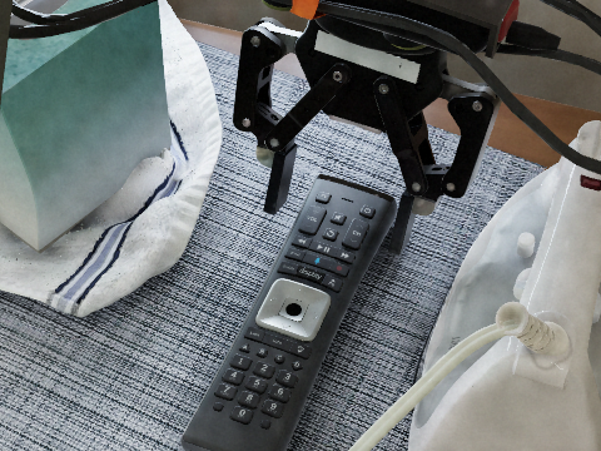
Distance of the point at (572, 83) from the lens? Use metres. Answer in JSON. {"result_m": 0.935}
In this image, which is closer: the point at (283, 375) or the point at (596, 114)? Answer in JSON. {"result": "point at (283, 375)"}
Tell me: the point at (427, 316) or the iron power cord at (427, 382), which is nearer the camera? Answer in JSON. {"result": "iron power cord at (427, 382)"}
The point at (540, 353) vs the point at (391, 165), which is nearer the lens? Answer in JSON. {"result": "point at (540, 353)"}
Depth reading at the point at (328, 360)? Use metres. Answer in JSON. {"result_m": 0.723}
The iron power cord at (427, 382) to the point at (427, 316), how far? Use metres. Answer in JSON. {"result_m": 0.202}
How far do you reckon the point at (391, 165) is from the point at (572, 83)? Use metres. Answer in JSON. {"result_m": 0.198}
